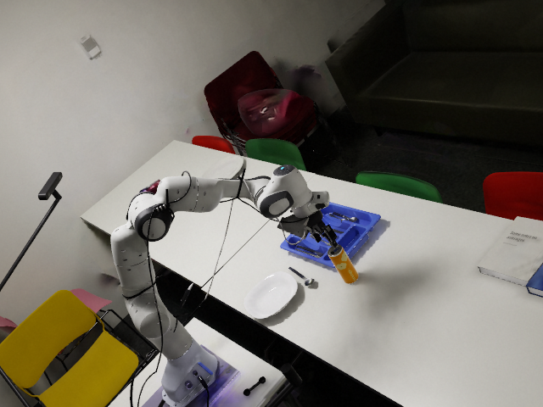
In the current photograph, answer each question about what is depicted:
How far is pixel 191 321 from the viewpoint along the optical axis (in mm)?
2554

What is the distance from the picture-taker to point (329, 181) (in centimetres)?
287.7

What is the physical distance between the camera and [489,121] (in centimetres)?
339.8

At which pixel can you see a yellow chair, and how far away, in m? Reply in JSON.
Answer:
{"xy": [44, 333], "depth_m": 3.262}

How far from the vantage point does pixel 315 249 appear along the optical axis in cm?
254.3

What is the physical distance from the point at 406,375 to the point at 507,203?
0.833m

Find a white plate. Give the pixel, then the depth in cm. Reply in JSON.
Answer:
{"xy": [281, 285], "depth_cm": 247.0}

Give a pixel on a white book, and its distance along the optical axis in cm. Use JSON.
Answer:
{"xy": [531, 243], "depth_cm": 199.2}

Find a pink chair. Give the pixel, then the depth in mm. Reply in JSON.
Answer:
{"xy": [92, 300], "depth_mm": 3718}

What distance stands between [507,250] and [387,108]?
2.094 m

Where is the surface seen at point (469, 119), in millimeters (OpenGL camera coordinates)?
(1073, 457, -3496)

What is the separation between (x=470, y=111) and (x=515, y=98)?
0.265 metres

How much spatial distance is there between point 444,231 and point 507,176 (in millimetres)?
309

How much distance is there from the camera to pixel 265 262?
2.648 meters

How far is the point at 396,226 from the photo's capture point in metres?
2.418

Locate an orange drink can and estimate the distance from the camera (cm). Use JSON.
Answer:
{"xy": [335, 256], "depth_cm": 222.9}

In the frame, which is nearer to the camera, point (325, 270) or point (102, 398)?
point (325, 270)

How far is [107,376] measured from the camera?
3090mm

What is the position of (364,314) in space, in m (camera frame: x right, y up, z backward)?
(0.310, -0.369, -2.159)

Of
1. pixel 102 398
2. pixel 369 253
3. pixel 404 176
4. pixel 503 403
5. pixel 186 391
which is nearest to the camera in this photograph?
pixel 503 403

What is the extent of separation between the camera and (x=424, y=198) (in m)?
2.545
